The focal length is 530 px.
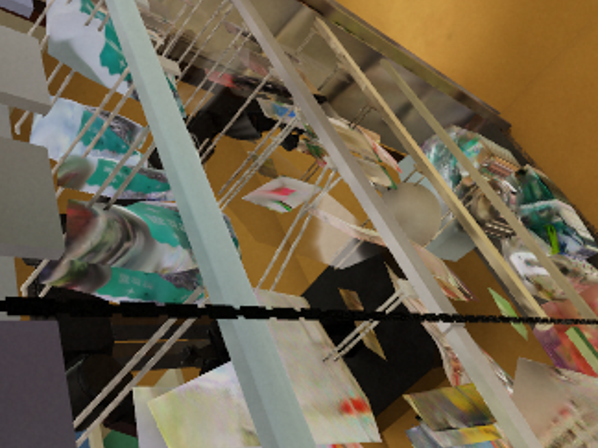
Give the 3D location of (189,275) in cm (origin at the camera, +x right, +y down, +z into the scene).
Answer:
(-13.4, 6.5, 72.2)

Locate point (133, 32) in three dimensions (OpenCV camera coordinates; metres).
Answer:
(-0.176, -0.213, 0.611)

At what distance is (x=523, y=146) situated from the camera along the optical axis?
1.89 m

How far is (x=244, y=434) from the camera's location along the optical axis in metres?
0.54

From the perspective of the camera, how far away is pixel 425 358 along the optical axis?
180.4cm

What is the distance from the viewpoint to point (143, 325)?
4.959 feet

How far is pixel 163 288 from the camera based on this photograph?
69.5 centimetres

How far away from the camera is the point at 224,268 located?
0.42 meters

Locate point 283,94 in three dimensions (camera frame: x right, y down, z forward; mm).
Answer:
(-23, -255, 1043)

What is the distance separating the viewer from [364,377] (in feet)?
6.53

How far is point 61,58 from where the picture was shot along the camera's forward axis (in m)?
0.73

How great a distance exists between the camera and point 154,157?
130.0 centimetres
